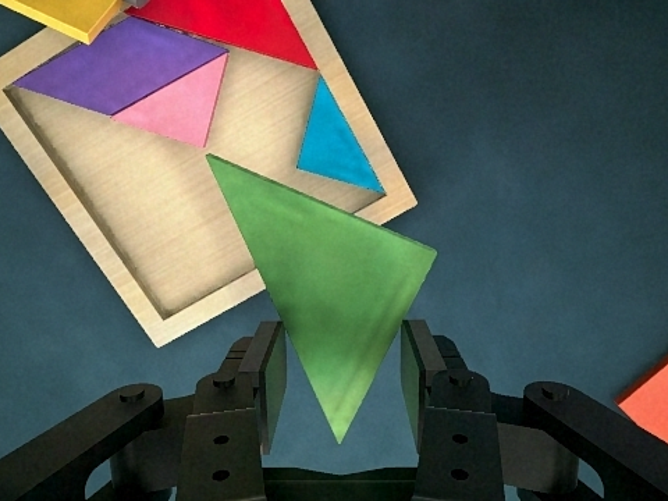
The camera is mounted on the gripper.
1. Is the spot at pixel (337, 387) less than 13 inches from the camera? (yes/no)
Yes
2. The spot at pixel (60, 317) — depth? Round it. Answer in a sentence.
Along the camera's viewing axis, the spot at pixel (60, 317) is 8 inches out.
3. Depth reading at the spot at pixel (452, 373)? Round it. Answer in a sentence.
The camera sees the spot at pixel (452, 373) at a depth of 4 inches.
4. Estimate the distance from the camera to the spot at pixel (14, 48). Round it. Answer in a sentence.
The camera sees the spot at pixel (14, 48) at a depth of 7 inches.
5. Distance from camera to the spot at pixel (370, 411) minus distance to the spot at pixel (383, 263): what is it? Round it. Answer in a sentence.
In this image, the spot at pixel (370, 411) is behind the spot at pixel (383, 263) by roughly 3 inches.
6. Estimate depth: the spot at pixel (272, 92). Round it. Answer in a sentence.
The distance between the lens and the spot at pixel (272, 92) is 7 inches.
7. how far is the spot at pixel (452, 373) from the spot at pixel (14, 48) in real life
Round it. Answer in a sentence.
In the real scene, the spot at pixel (14, 48) and the spot at pixel (452, 373) are separated by 7 inches, point to point.
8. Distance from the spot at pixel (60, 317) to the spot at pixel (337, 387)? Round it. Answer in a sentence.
The straight-line distance between the spot at pixel (337, 387) and the spot at pixel (60, 317) is 5 inches.
